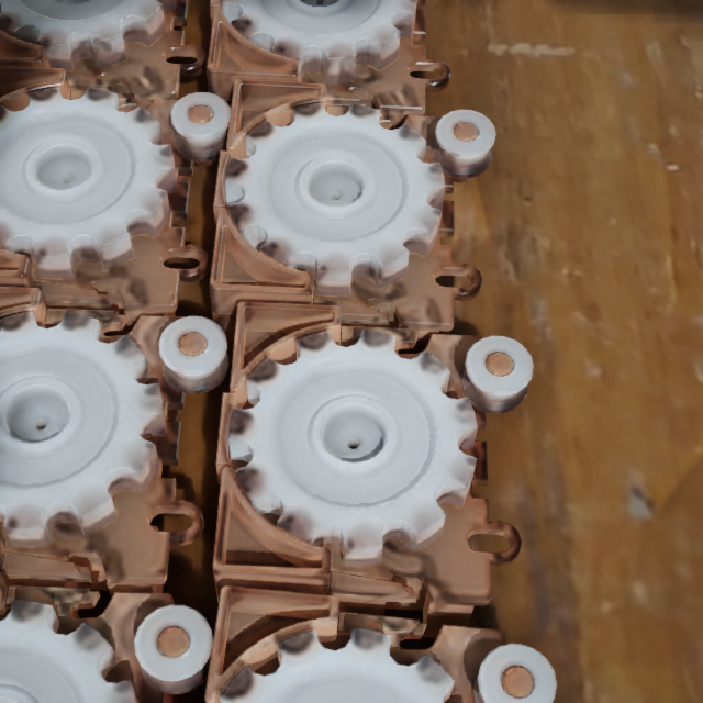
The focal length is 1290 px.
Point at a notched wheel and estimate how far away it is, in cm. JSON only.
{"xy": [290, 192], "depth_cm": 27.0}
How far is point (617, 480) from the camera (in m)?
0.268
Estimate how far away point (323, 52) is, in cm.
29.2
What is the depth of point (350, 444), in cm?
24.5
